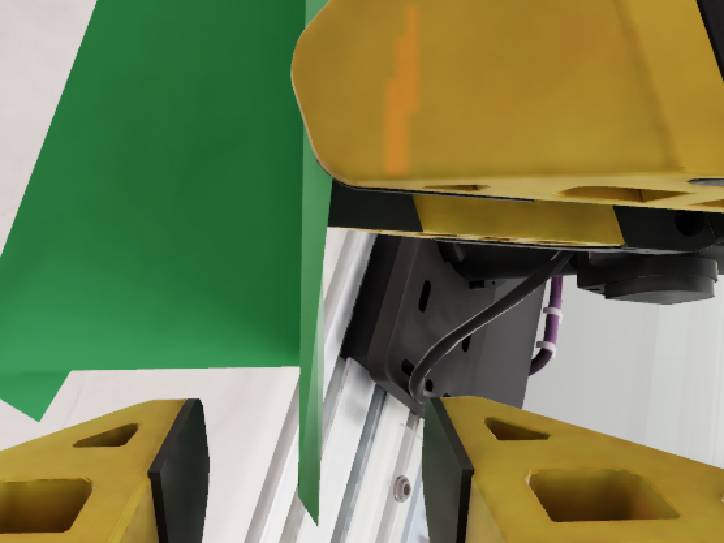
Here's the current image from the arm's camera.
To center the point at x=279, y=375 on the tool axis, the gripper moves 1.9 centimeters to the left and 15.4 centimeters down.
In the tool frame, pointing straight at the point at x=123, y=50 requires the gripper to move up.
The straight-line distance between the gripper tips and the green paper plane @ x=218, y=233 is 4.9 centimeters.
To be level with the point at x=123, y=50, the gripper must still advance 5.3 centimeters.
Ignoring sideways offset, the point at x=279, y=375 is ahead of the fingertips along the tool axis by 18.7 centimeters.
